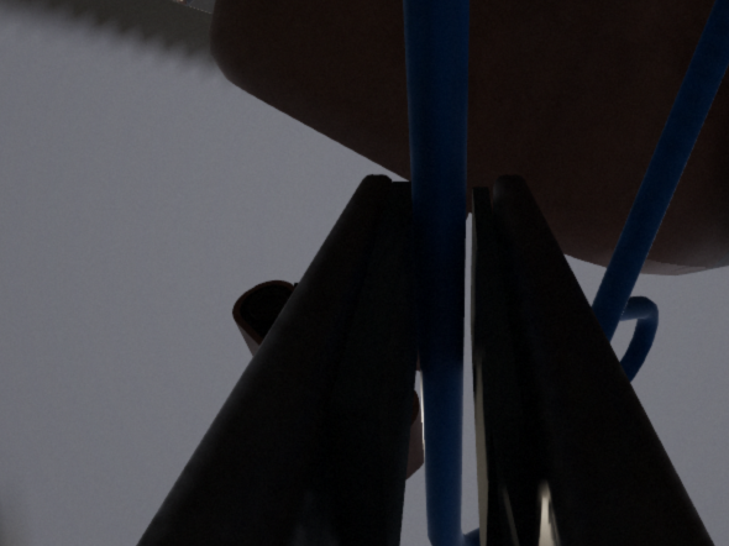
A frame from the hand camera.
Query: The surface at x=171, y=502 or the surface at x=723, y=166: which one is nearer the camera?
A) the surface at x=171, y=502 B) the surface at x=723, y=166
Result: A
Query: What is the true 3D distance from the surface at x=331, y=20 to the surface at x=171, y=502?
A) 10.1 inches B) 14.5 inches
Result: A
Query: Okay, the surface at x=331, y=20 versus the surface at x=461, y=103: which one's closer to the camera?
A) the surface at x=461, y=103 B) the surface at x=331, y=20
Result: A
Query: Depth estimate for the surface at x=597, y=176, please.
A) 7.2 inches B) 4.4 inches
Result: A
